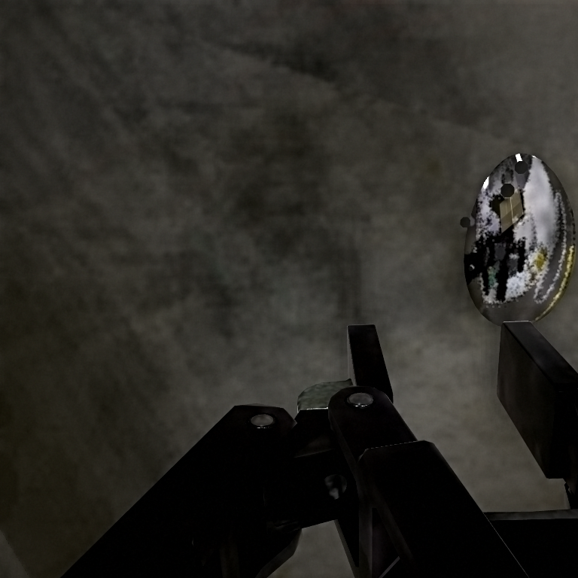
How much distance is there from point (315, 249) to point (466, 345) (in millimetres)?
52

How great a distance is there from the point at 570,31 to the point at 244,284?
105mm

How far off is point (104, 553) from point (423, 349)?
12.2cm

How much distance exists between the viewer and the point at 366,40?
16.3cm

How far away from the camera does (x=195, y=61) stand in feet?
0.543

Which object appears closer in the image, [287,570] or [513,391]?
[513,391]

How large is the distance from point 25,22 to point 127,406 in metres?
0.107

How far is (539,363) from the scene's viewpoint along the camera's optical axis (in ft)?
0.458

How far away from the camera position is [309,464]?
0.116 m

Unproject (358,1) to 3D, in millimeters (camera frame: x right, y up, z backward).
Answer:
(17, 70, -160)

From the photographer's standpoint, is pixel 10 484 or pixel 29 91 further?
pixel 10 484

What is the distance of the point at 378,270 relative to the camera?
0.182m

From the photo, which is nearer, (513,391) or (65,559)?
(513,391)

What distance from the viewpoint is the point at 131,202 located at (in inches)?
6.93

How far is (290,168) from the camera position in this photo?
17.4cm

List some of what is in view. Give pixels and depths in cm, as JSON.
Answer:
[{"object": "spoon", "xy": [538, 239], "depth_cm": 17.5}]

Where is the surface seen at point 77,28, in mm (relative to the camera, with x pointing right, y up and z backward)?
(-52, 64, -163)

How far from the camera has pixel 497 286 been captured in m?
0.181
